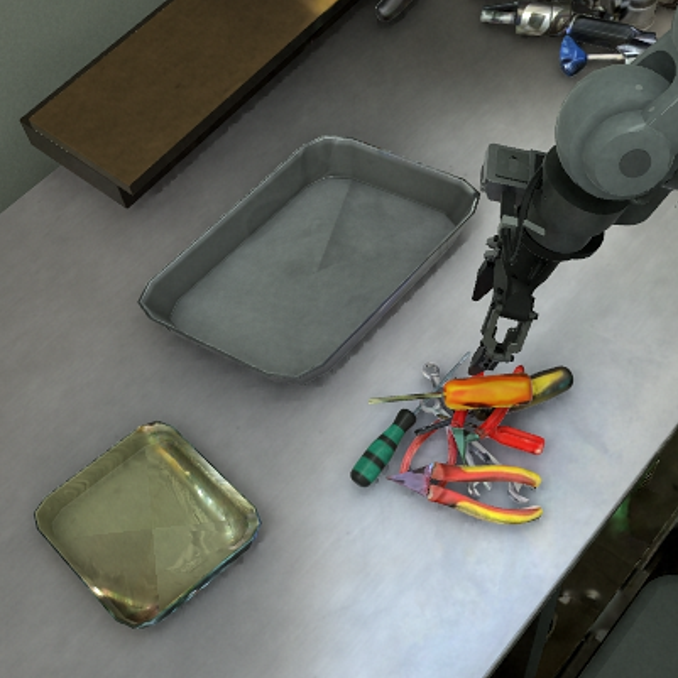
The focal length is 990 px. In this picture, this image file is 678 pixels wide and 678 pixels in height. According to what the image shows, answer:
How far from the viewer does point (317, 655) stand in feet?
3.114

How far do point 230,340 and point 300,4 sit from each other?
0.527 m

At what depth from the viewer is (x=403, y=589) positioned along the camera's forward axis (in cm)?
97.8

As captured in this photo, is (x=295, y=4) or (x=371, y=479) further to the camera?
(x=295, y=4)

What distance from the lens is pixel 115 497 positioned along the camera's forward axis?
1.059 metres

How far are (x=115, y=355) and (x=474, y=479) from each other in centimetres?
45.0

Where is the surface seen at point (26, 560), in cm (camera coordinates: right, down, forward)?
(-32.9, 23.3, 103.2)

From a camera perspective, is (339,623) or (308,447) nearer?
(339,623)

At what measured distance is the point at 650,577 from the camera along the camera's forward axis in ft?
6.063

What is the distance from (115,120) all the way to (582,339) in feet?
2.157

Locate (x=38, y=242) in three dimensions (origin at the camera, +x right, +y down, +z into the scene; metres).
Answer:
(-0.388, -0.124, 1.278)

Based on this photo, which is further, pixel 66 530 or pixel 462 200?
pixel 462 200

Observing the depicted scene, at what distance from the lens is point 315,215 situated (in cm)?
125.7

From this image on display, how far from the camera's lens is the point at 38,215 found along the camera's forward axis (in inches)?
51.34

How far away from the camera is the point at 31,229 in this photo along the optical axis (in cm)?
129.2

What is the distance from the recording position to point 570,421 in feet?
3.496

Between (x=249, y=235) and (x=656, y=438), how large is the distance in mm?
545
